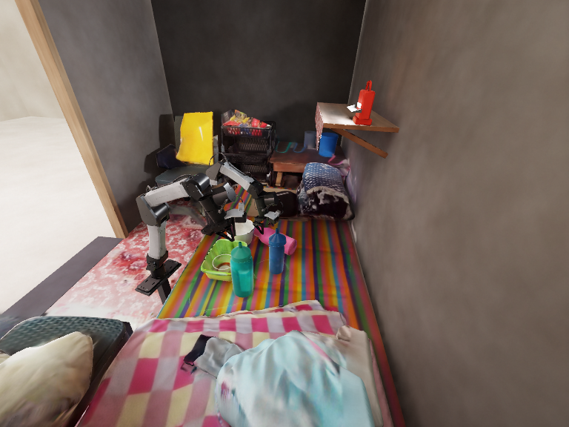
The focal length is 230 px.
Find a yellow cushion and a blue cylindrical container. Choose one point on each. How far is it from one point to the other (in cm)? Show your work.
Yellow cushion: at (193, 129), depth ≈ 193.1 cm
Blue cylindrical container: at (327, 141), depth ≈ 199.4 cm
Offset across the image ≈ 113.0 cm
Depth offset = 199.4 - 193.1 = 6.3 cm
Distance = √(offset across the image² + depth offset²) = √(113.0² + 6.3²) = 113.2 cm
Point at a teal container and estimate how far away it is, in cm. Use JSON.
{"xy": [241, 270], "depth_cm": 95.7}
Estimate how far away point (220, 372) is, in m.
0.651
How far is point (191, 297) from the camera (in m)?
1.044
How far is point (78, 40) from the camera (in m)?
1.367
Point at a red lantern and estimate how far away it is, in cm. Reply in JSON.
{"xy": [361, 116], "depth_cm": 98.3}
